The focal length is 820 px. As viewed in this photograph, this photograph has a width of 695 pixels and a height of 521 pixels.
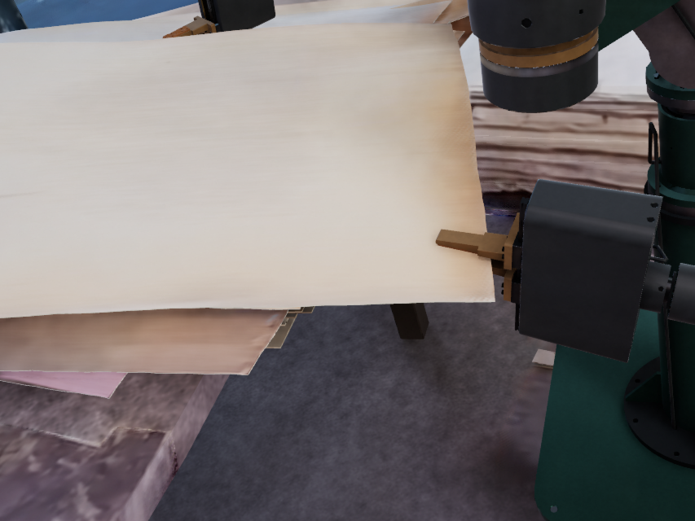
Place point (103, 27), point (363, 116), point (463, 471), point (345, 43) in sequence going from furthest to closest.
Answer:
point (463, 471) > point (103, 27) > point (345, 43) > point (363, 116)

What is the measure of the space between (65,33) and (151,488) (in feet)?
3.030

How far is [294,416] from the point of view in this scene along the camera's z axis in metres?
1.875

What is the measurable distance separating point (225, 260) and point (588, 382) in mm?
929

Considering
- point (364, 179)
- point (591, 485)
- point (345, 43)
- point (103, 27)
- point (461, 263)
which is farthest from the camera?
point (103, 27)

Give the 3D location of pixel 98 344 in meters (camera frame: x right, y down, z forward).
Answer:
(-0.245, 0.083, 0.814)

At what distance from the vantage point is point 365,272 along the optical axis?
2.113 feet

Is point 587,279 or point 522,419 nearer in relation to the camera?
point 587,279

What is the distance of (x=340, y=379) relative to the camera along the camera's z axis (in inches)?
75.89

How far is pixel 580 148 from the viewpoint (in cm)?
200.7

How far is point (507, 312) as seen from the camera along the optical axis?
195.5 cm

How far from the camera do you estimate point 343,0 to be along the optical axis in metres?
1.275

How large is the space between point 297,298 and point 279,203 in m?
0.118

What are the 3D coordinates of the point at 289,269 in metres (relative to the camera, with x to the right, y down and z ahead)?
(-0.046, 0.007, 0.656)

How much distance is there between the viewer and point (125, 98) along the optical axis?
87.8 cm

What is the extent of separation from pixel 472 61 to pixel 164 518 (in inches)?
53.36

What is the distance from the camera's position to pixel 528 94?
0.576 m

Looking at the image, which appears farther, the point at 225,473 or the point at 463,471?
the point at 225,473

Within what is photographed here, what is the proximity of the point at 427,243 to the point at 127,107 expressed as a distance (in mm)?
387

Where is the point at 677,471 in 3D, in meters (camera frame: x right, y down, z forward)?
(0.497, 0.318, 1.232)

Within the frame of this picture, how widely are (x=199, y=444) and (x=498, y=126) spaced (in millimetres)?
1070

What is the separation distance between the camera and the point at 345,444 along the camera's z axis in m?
1.767

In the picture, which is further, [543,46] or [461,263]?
[461,263]
